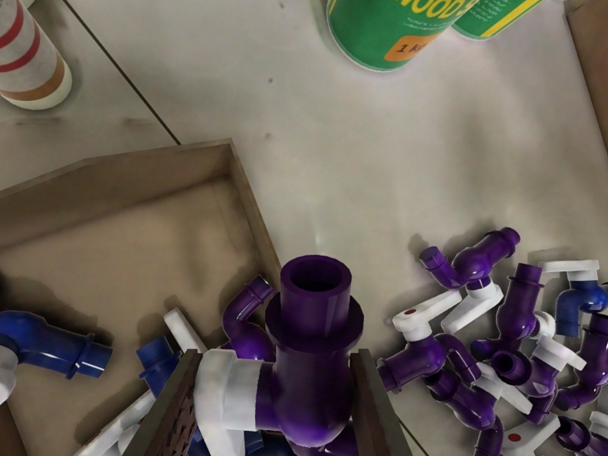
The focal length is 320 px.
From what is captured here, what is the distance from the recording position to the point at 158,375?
0.188 meters

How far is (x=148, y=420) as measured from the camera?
8.0 cm

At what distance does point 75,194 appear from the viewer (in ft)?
0.588

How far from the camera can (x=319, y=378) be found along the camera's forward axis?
3.41 inches

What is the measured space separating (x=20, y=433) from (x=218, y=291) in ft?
0.468

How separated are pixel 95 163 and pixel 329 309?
15.2cm

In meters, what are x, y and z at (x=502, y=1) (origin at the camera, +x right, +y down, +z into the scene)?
(0.160, -0.183, 0.267)

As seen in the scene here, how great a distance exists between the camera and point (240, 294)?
0.706ft

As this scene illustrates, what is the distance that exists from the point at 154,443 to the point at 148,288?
16.0cm

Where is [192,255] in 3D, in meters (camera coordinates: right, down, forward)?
(-0.080, 0.019, 0.228)

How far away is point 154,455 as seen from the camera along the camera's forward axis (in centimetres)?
7.2

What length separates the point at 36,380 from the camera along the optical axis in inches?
7.74

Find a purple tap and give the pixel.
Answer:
(224,410)

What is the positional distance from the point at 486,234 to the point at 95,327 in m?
0.316

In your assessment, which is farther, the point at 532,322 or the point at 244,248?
the point at 532,322

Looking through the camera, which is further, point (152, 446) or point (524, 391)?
point (524, 391)

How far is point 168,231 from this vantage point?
0.736 ft

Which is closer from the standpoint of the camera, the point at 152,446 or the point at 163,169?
the point at 152,446

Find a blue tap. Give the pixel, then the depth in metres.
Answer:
(580, 297), 0.298 metres
